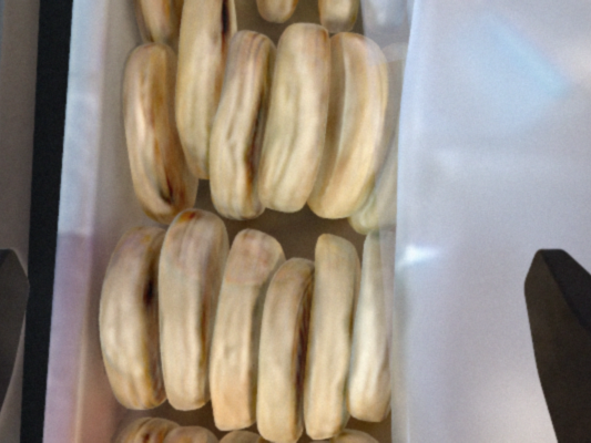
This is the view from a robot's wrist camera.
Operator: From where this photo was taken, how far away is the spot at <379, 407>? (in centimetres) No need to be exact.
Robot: 29 centimetres.
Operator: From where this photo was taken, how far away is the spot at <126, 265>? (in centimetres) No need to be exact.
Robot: 28 centimetres.
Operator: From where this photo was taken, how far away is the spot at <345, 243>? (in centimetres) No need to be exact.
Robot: 32 centimetres.
